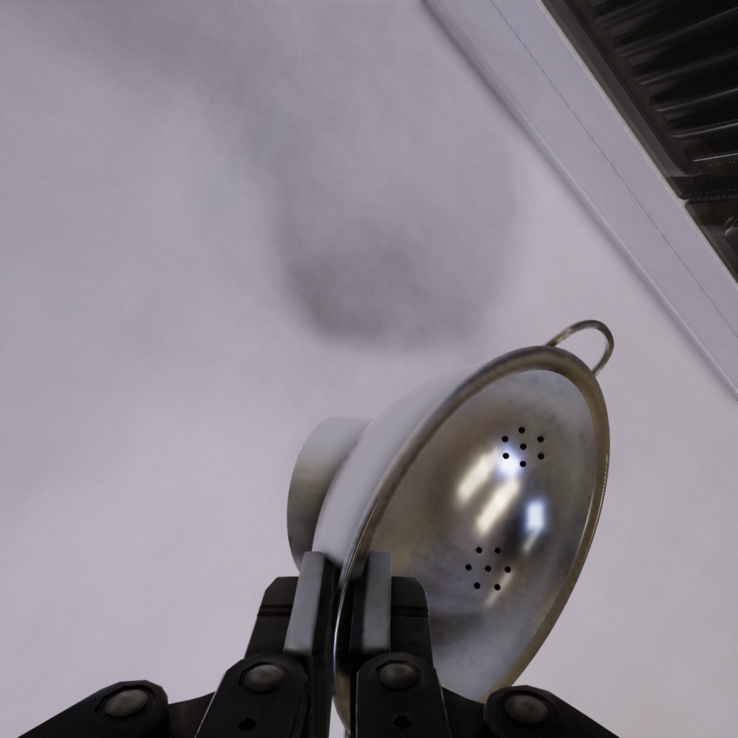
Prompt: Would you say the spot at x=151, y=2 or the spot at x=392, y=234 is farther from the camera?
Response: It would be the spot at x=392, y=234.

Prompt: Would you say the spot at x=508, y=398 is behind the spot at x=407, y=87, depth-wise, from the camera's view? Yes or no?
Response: No.

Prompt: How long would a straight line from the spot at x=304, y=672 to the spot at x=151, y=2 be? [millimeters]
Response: The distance is about 202 millimetres.

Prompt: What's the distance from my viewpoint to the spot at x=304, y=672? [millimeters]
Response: Looks like 93 millimetres.

